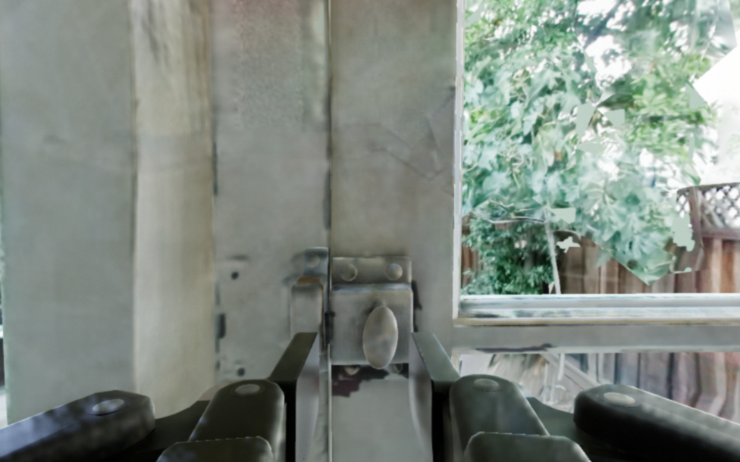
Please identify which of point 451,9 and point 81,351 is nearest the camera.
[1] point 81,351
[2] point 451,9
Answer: [1]
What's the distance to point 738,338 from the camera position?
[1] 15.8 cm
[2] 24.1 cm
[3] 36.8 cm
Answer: [1]
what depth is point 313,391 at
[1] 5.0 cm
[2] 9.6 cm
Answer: [2]
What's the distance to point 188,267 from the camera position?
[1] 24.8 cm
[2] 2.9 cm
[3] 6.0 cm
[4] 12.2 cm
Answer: [4]
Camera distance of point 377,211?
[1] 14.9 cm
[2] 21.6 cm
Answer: [1]
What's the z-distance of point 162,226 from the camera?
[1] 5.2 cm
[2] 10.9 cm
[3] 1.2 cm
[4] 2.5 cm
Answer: [2]
